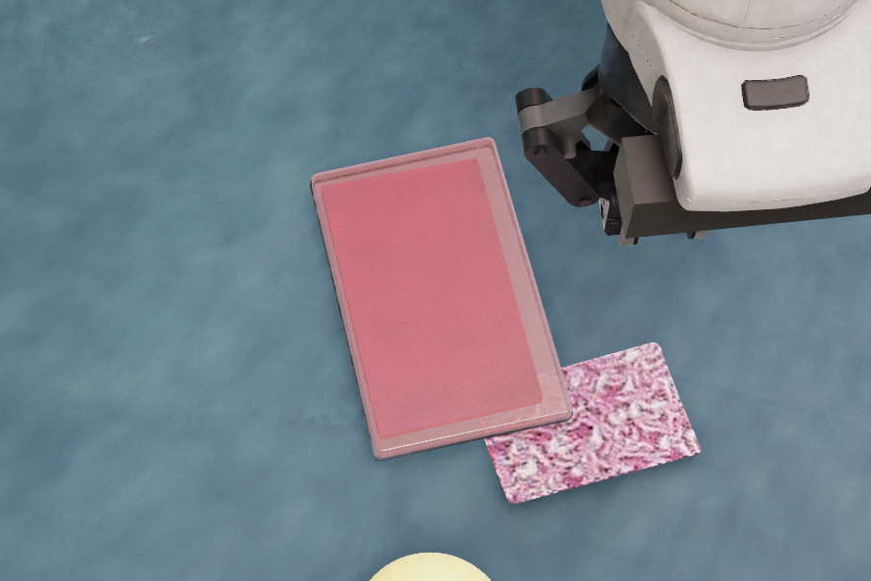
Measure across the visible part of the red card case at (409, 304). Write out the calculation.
Physical span ≈ 8.4 cm
Endpoints: (342, 320), (533, 275)
Apparent span = sqrt((533 - 342)^2 + (320 - 275)^2) = 196 px
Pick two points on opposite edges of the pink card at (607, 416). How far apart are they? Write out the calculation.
Physical span ≈ 8.5 cm
Endpoints: (488, 450), (679, 397)
Apparent span = sqrt((679 - 488)^2 + (450 - 397)^2) = 198 px
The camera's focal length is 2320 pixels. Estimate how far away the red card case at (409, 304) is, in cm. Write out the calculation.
Distance = focal length * physical span / apparent span = 2320 * 8.4 / 196 = 99.4 cm
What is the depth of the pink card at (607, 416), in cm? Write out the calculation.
Distance = focal length * physical span / apparent span = 2320 * 8.5 / 198 = 99.6 cm
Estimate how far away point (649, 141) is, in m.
0.77
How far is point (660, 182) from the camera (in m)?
0.76
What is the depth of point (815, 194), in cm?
74.4
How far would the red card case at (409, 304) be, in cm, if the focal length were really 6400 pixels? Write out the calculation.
Distance = focal length * physical span / apparent span = 6400 * 8.4 / 196 = 274.3 cm
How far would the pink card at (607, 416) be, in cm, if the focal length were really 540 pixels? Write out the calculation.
Distance = focal length * physical span / apparent span = 540 * 8.5 / 198 = 23.2 cm
